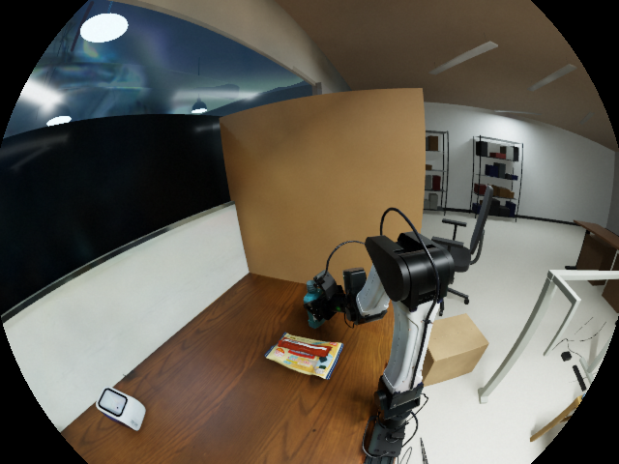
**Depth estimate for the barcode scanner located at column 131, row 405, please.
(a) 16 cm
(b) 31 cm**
(b)

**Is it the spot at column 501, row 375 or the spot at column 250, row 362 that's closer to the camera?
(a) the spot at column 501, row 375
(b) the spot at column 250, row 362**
(b)

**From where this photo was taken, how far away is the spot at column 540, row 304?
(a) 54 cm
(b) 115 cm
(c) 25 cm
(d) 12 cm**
(a)

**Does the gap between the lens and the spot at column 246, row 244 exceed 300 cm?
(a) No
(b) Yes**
(a)

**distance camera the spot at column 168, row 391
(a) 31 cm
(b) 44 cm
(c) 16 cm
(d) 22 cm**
(b)

